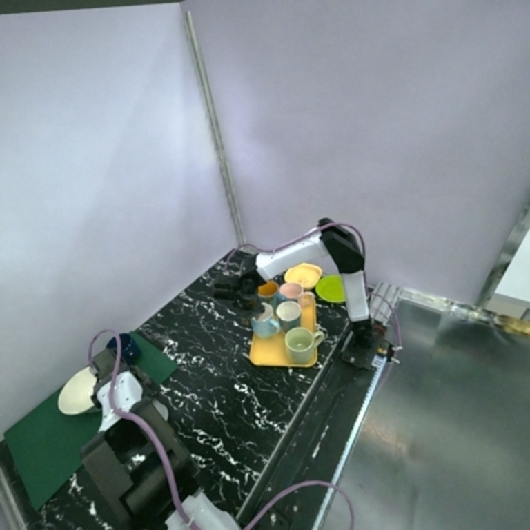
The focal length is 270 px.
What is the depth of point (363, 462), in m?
0.64
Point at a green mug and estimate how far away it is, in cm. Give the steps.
Pixel: (296, 337)
Edges: (291, 360), (308, 330)
Size in pixels = √((308 − 291)² + (360 − 330)²) = 34 px
True size ≈ 11.1 cm
Depth = focal length × true size / size in pixels = 270 × 11.1 / 34 = 88.1 cm
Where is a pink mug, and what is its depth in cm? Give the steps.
Pixel: (293, 288)
Edges: (283, 284), (309, 302)
Size in pixels = √((309 − 283)² + (302 − 284)²) = 32 px
True size ≈ 12.1 cm
Depth = focal length × true size / size in pixels = 270 × 12.1 / 32 = 102.1 cm
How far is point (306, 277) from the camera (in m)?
1.17
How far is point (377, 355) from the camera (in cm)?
85.2
